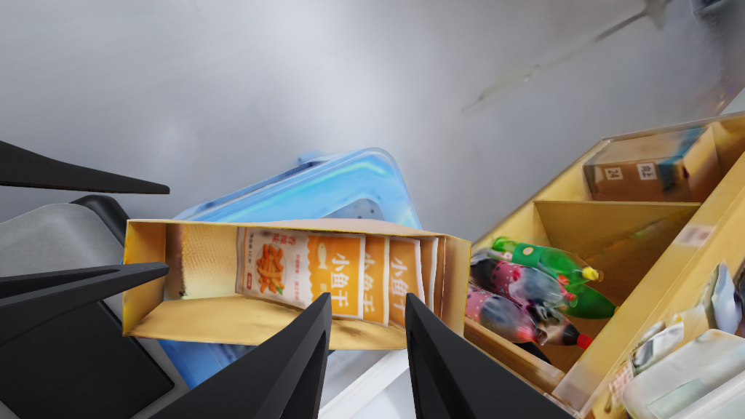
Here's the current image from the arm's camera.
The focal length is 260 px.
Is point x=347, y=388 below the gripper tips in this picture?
yes
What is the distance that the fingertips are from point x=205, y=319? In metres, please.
0.140 metres
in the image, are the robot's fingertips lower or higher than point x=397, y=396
higher
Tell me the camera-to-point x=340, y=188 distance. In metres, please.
0.269 metres
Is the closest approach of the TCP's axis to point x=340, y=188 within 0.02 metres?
no
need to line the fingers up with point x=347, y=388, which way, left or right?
left
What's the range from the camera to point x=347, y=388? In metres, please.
0.183 metres
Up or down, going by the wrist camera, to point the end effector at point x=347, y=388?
down
